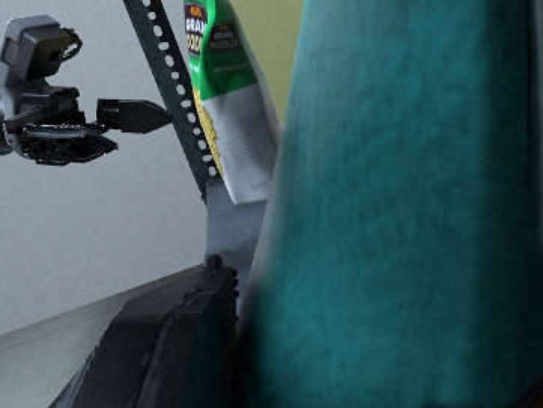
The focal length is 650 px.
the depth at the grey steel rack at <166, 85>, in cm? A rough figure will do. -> 85 centimeters
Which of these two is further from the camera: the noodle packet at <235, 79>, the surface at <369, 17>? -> the noodle packet at <235, 79>
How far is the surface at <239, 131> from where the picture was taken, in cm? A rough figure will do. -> 70 centimeters
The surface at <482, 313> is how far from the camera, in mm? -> 47 millimeters
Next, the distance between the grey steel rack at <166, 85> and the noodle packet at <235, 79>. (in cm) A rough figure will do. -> 19 centimeters
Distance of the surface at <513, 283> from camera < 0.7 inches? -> no
